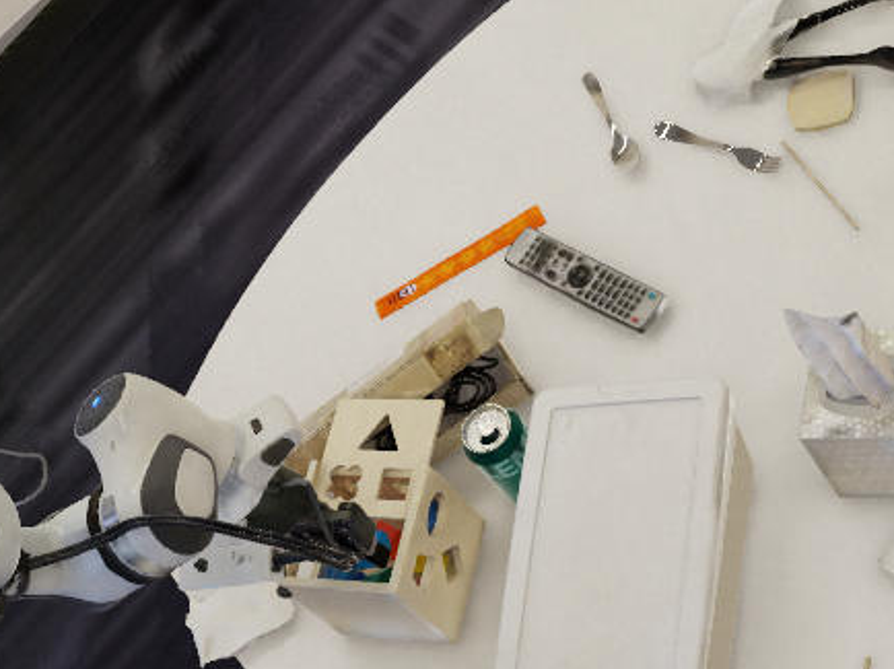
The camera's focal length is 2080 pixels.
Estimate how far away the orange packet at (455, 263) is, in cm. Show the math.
Actual span ≈ 21.6 cm
Opposite edges: (377, 310), (541, 213)
Span in pixels = √((541 - 377)² + (310 - 213)²) = 191 px
Distance from the camera = focal length · actual span / span in pixels = 2080 · 21.6 / 191 = 235.2 cm
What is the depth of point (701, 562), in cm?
188.6
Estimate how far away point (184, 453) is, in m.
1.836
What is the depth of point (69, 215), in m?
3.796
